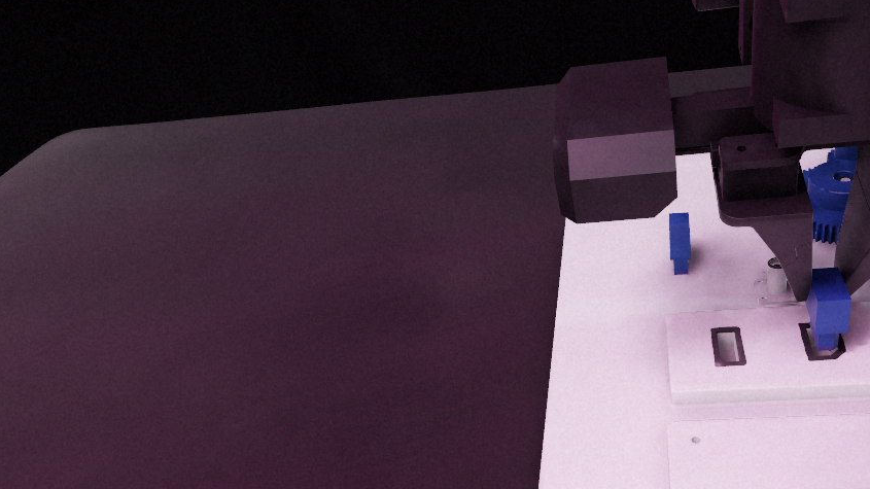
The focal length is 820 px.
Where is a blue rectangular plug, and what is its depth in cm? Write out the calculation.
Position in the image: (832, 310)
Edges: (825, 267), (833, 349)
Span in the image = √((833 - 825)² + (349 - 267)²) = 82 px
Physical span ≈ 3.2 cm
Distance from the camera = focal length · physical span / span in the image = 820 · 3.2 / 82 = 32.0 cm
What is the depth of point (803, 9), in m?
0.21
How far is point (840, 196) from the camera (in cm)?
39.3
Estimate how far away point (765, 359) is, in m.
0.33
